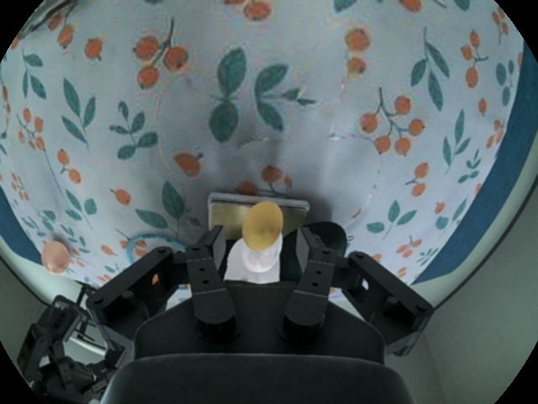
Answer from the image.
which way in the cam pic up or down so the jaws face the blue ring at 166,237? down
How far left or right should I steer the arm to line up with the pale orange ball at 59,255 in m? 0.361 left
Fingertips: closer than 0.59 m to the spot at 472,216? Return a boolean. True
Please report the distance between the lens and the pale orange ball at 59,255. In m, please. 0.224
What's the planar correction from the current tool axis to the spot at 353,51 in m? 0.075 right and 0.151 up
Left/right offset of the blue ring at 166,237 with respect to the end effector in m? 0.122 left
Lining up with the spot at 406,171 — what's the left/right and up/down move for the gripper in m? 0.166 right and 0.049 up
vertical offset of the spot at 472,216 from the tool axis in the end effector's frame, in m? 0.030 down
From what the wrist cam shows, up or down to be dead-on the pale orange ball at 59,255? down
